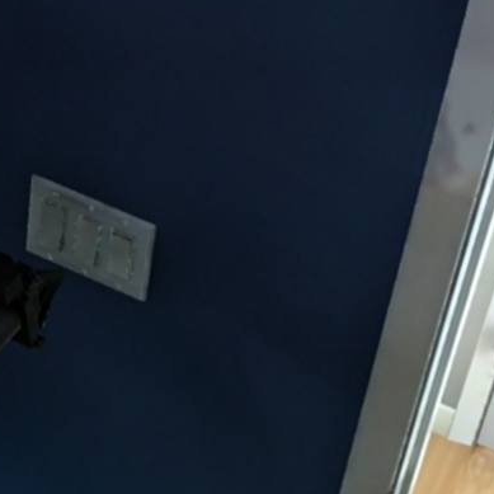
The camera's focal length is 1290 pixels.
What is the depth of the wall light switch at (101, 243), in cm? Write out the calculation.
Real span: about 16.2 cm
Edge pixels: (29, 212), (150, 264)
Span in pixels = sqrt((150 - 29)^2 + (264 - 212)^2) = 132 px
Distance from the camera = focal length * real span / span in pixels = 1290 * 16.2 / 132 = 158.3 cm
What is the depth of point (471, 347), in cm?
284.5
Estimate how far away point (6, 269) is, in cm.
125.7
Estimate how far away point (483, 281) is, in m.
2.752
